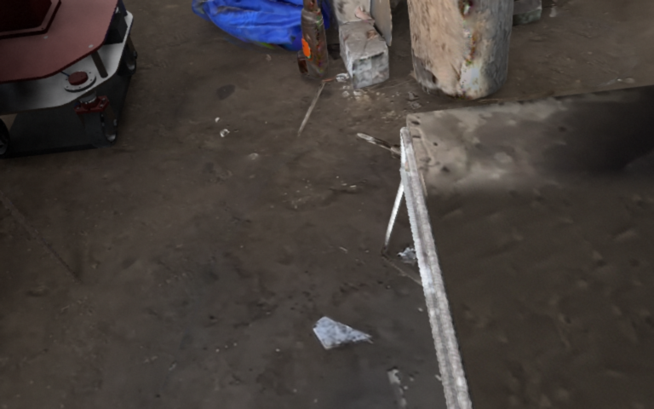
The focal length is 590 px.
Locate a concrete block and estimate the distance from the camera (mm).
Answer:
(358, 39), 1800 mm

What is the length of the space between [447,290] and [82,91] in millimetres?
1247

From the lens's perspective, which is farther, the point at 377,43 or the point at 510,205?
the point at 377,43

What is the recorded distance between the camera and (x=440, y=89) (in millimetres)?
1720

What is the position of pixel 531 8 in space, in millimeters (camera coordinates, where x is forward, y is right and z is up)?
(1941, 672, 642)

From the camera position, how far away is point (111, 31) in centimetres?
167.2

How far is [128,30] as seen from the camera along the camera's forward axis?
1.745 m

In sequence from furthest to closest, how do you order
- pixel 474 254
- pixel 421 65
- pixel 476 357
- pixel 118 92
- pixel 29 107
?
pixel 118 92 → pixel 421 65 → pixel 29 107 → pixel 474 254 → pixel 476 357

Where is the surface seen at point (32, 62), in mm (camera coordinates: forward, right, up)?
(1504, -748, 361)

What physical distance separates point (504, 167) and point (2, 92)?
1395 millimetres

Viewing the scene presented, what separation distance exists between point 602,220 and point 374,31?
4.102 ft

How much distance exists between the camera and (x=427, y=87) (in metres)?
1.753

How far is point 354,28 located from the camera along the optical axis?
1.844 metres

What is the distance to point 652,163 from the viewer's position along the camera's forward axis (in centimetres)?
76.5

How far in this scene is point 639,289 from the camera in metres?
0.647

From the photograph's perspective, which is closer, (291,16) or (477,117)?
(477,117)

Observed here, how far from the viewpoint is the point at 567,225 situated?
2.344 feet

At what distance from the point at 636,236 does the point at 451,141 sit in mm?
265
